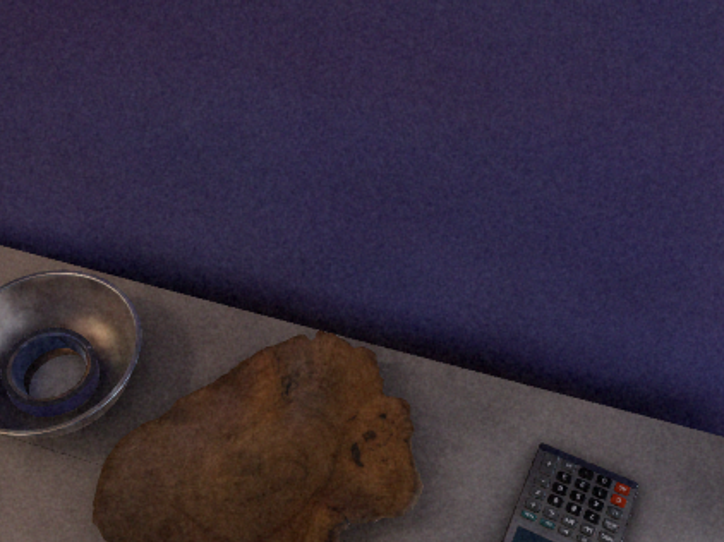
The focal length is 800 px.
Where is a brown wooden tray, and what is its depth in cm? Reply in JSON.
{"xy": [258, 518], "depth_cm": 76.7}
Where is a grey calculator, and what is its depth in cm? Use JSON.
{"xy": [591, 525], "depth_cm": 75.2}
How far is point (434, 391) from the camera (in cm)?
85.6
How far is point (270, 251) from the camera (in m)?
0.859
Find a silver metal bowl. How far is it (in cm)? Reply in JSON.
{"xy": [110, 307], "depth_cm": 86.5}
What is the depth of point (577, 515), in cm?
75.9
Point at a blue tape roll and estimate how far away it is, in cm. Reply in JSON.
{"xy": [26, 357], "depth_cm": 85.9}
